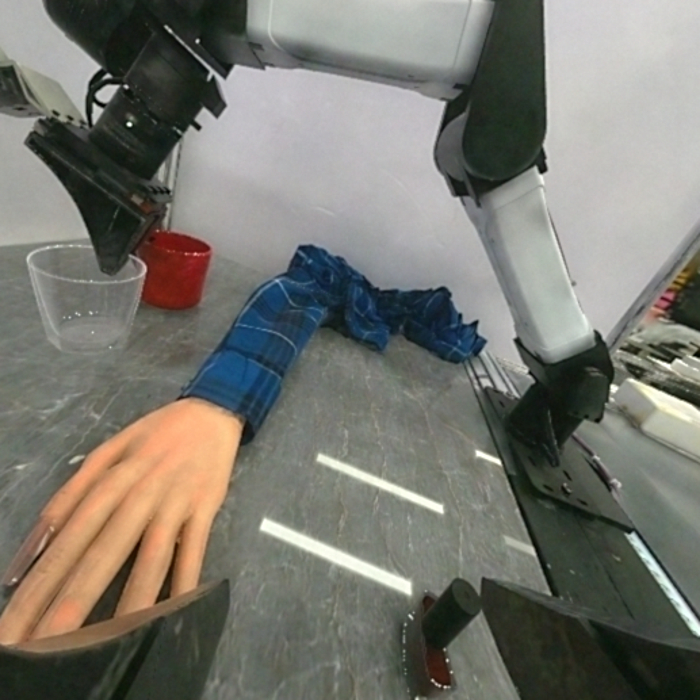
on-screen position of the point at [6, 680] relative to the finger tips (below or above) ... below
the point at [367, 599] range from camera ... 0.192 metres
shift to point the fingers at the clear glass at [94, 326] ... 0.219 metres to the left, 0.046 metres up
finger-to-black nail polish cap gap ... 0.090 metres
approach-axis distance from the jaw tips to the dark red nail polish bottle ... 0.041 metres
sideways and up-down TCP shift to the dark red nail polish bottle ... 0.038 metres to the right, 0.101 metres down
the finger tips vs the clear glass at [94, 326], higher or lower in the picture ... lower
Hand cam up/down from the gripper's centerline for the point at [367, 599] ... down
